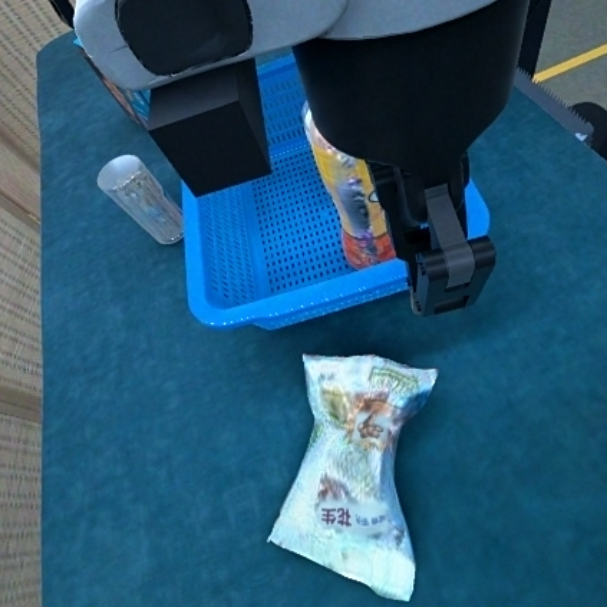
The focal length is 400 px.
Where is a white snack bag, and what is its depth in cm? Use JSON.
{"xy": [358, 442], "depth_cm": 31.2}
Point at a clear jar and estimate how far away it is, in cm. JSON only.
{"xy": [157, 213], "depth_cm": 50.0}
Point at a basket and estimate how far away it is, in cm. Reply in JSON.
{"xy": [214, 307], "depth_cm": 35.4}
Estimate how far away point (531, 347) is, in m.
0.377
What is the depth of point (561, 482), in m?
0.322
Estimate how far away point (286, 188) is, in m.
0.544
